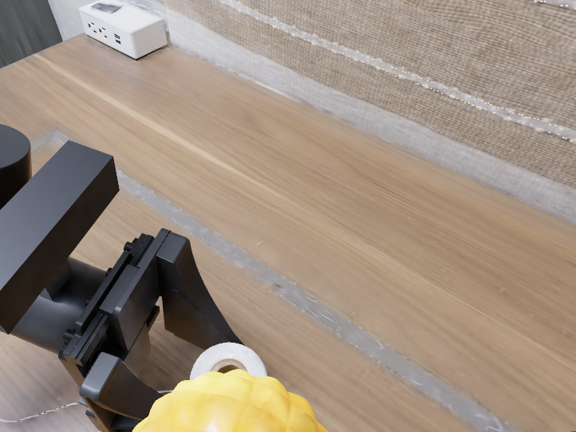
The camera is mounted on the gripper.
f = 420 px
1. Give me the width of the white power outlet box, please.
8.3 cm or so.
